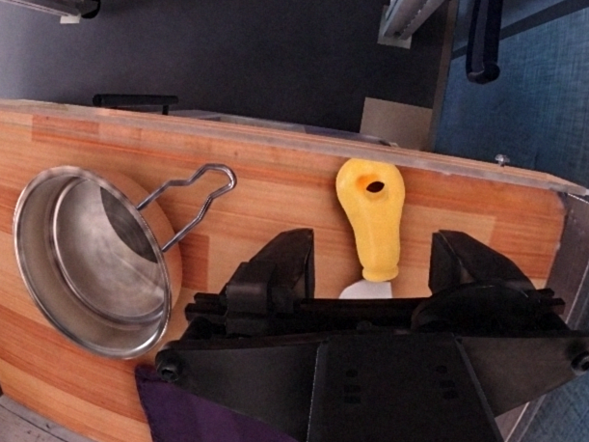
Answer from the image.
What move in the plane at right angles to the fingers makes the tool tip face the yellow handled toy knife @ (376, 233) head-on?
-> right 0.002 meters and up 0.001 meters
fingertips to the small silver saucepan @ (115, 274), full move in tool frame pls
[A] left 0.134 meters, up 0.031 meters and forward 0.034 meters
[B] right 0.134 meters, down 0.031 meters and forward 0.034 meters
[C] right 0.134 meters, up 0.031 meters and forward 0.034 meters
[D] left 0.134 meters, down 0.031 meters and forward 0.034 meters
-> D
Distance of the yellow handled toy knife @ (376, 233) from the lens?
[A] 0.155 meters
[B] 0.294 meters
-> A
